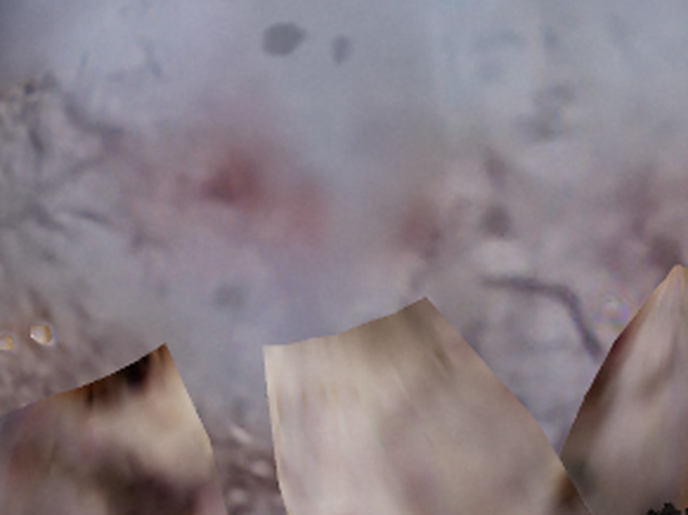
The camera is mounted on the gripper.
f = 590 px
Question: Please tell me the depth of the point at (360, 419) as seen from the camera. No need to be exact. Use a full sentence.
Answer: In this image, the depth of the point at (360, 419) is roughly 5 centimeters.

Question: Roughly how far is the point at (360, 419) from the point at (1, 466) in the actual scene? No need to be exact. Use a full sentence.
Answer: The distance of the point at (360, 419) from the point at (1, 466) is about 3 centimeters.

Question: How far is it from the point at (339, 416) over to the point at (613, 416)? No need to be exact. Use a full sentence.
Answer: From the point at (339, 416) to the point at (613, 416) it is 3 centimeters.

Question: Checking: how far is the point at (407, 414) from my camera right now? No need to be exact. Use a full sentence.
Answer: From the look of it, the point at (407, 414) is 5 centimeters from the camera.

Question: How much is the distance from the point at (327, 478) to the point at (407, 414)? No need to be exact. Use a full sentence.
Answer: The Euclidean distance from the point at (327, 478) to the point at (407, 414) measures 1 centimeter.

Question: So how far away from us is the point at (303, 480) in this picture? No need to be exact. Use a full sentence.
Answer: Looking through the camera, the point at (303, 480) is about 5 centimeters away.

